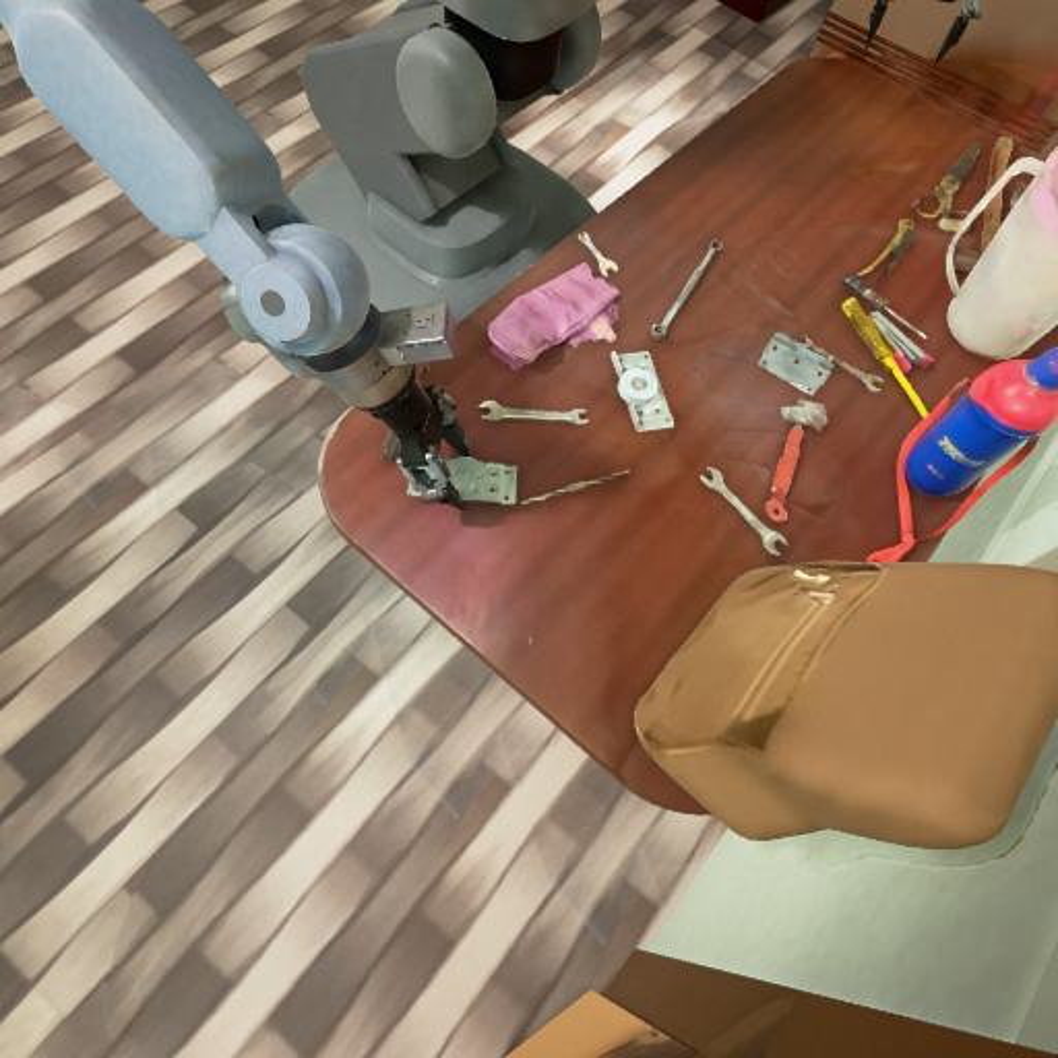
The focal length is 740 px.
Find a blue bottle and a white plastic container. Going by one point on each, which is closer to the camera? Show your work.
Blue bottle: at (968, 437), depth ≈ 77.8 cm
White plastic container: at (1025, 265), depth ≈ 86.6 cm
Comparison: 77.8 < 86.6
Answer: blue bottle
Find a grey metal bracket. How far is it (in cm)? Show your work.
Pixel: (802, 381)
Edge pixels: (769, 344), (826, 379)
Apparent size = √((826 − 769)² + (379 − 344)²) = 67 px
Physical size ≈ 8.5 cm
Distance from the camera = focal length × physical size / apparent size = 740 × 8.5 / 67 = 93.9 cm
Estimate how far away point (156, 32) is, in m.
0.509
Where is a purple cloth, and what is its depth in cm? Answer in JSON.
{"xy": [573, 313], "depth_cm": 93.7}
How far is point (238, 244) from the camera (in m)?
0.514
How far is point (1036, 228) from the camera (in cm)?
83.7
